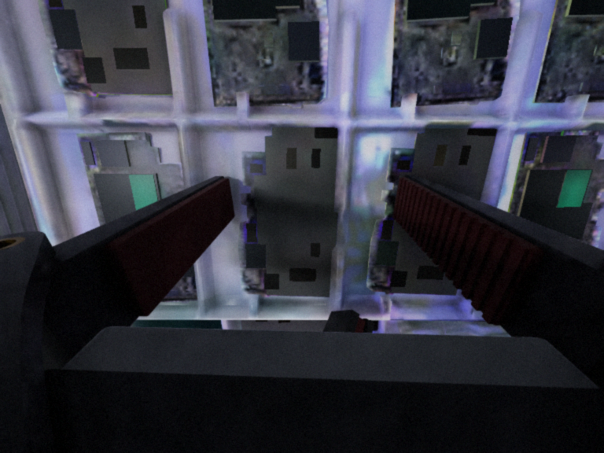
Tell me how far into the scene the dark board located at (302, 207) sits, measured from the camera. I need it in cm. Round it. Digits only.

11

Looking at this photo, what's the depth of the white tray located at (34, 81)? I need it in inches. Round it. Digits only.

4

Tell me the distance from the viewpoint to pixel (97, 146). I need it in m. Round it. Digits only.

0.11

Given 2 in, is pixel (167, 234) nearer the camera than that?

no

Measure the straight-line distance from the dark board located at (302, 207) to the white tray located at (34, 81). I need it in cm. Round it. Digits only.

14

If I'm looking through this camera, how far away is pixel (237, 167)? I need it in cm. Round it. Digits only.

11

